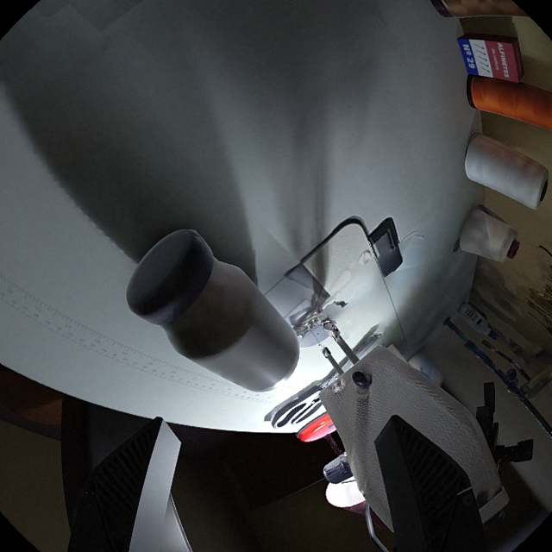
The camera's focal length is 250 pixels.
- Which object lies further away from the lens, the white thread cone at pixel column 479, row 235 or point column 166, row 473?
- the white thread cone at pixel column 479, row 235
- If I'm looking through this camera, how far away is point column 396, row 365? Don't use digits.
- fifteen centimetres
- Work out how far the container at pixel column 264, row 346 is from the camera's viewpoint. Don't use digits.
- thirteen centimetres
- Taking 20 centimetres as the threshold, is the thread stand at pixel column 529, row 387 beyond it from the camera? True or false?
- true
- Under 11 centimetres from the camera, the orange thread cone at pixel column 478, row 87? True or false?
- false
- How far into the scene is point column 377, row 510, counting from the camera? Don't use digits.
- ten centimetres
- How far off is point column 381, row 502 from whoever took this picture? Don't use digits.
- ten centimetres
- closer one? point column 515, row 253 / point column 340, row 388
- point column 340, row 388
